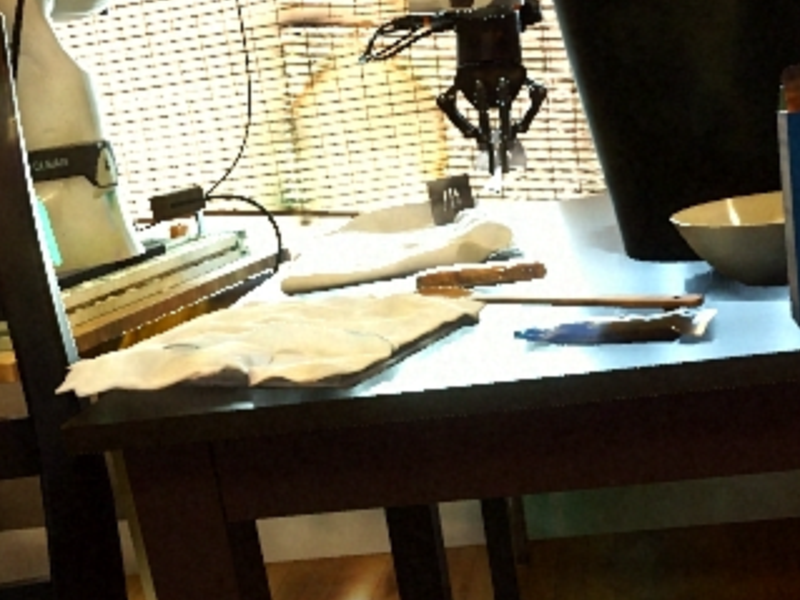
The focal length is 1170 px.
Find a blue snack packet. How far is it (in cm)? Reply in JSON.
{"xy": [610, 330], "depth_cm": 82.5}
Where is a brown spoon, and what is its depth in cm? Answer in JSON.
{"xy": [568, 297], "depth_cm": 97.3}
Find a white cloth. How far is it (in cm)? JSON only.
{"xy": [339, 357], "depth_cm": 82.0}
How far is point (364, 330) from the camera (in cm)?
88.6
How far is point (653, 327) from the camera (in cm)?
81.1
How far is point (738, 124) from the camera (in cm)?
102.2
